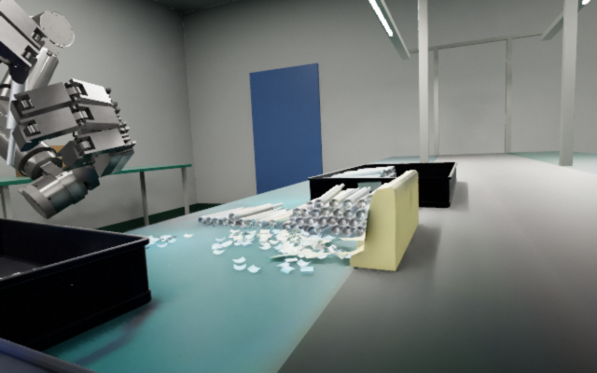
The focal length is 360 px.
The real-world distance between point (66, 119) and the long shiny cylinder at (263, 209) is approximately 363 mm.
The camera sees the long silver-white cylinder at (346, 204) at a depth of 551 mm.
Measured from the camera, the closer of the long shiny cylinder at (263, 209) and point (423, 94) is the long shiny cylinder at (263, 209).
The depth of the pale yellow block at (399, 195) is 402 mm.
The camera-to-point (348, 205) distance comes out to 550 mm.
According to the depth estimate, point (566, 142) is 1550 mm from the camera.
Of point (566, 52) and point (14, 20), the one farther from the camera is point (566, 52).
